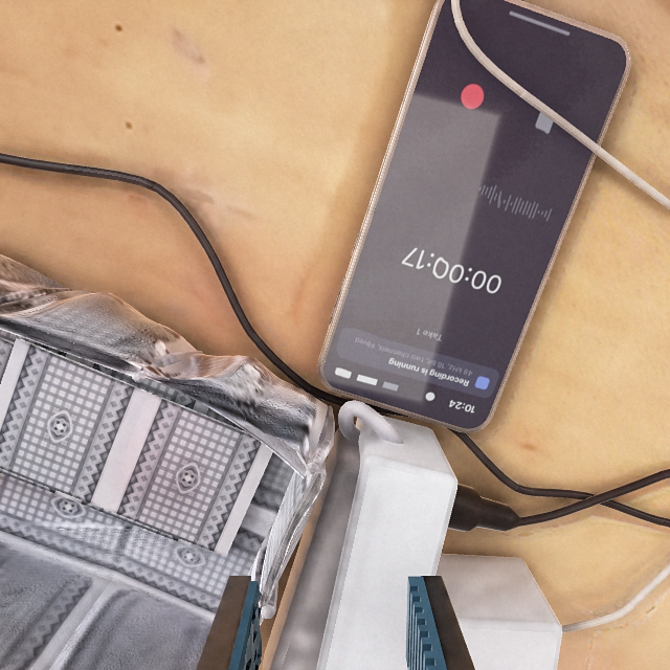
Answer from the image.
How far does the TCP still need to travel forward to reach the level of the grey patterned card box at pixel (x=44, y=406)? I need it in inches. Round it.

3 in

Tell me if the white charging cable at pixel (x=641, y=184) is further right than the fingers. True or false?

True

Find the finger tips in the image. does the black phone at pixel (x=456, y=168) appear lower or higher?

Higher

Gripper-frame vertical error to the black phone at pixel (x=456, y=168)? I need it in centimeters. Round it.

13 cm up

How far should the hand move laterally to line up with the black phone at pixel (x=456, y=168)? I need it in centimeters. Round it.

5 cm to the right

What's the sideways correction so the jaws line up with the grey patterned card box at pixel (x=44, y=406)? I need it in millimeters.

121 mm to the left

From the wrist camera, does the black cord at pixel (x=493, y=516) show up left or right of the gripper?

Right

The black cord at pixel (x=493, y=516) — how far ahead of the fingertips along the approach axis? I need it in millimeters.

88 mm

